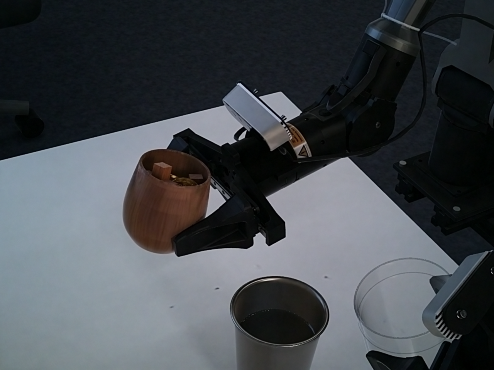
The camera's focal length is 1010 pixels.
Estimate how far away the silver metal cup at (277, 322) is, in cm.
90.3
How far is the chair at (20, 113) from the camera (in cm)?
253.5
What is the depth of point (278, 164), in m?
0.949
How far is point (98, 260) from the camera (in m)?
1.131
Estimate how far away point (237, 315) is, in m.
0.933
